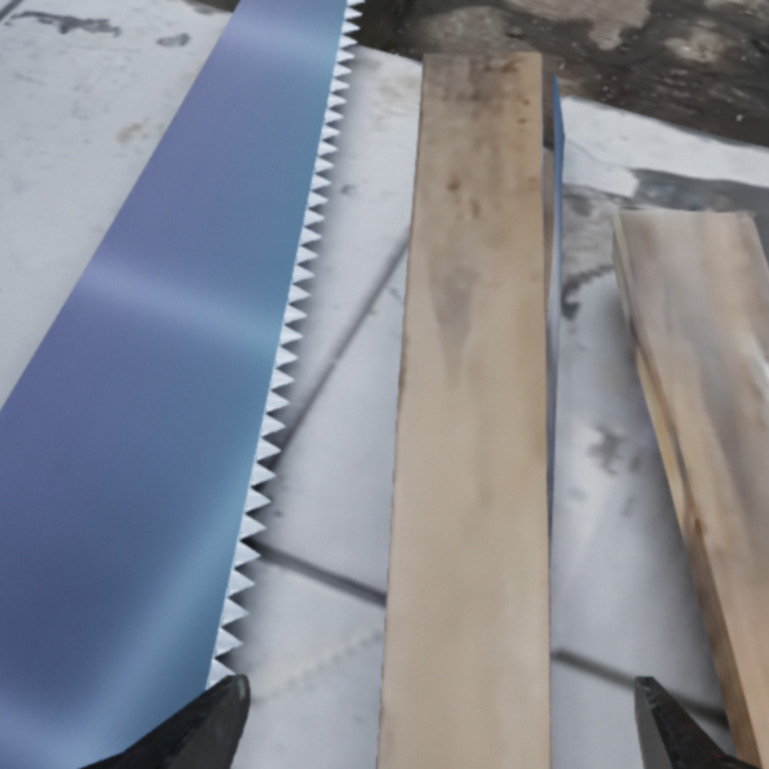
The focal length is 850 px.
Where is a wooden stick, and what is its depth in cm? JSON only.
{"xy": [469, 299], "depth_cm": 19.3}
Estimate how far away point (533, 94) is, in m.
0.223
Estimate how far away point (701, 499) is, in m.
0.200
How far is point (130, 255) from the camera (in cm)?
26.6
